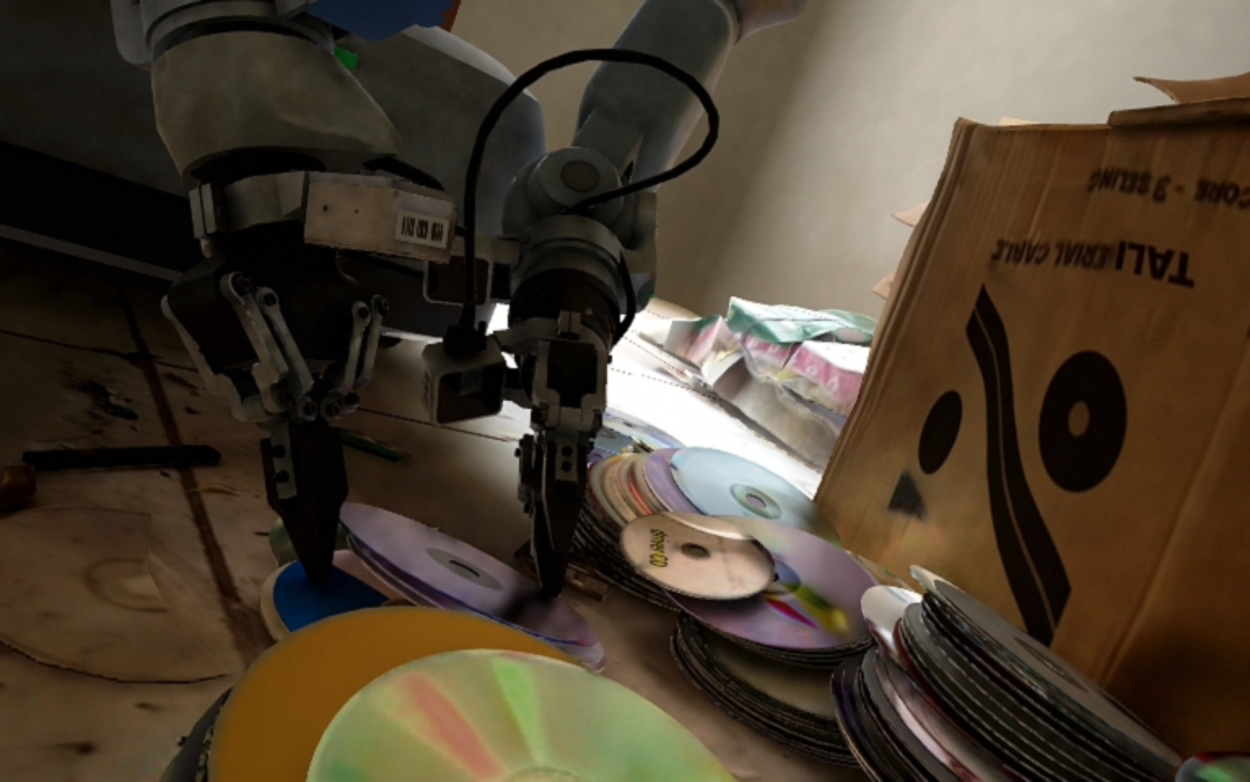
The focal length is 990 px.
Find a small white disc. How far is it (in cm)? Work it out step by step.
Position in the image: (651, 544)
Edges: (620, 536), (774, 575)
Size in pixels = √((774 − 620)² + (575 − 536)²) = 159 px
True size ≈ 7.9 cm
Depth = focal length × true size / size in pixels = 990 × 7.9 / 159 = 49.2 cm
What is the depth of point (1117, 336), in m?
0.524
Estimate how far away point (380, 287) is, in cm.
68.6
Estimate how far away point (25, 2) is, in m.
0.531
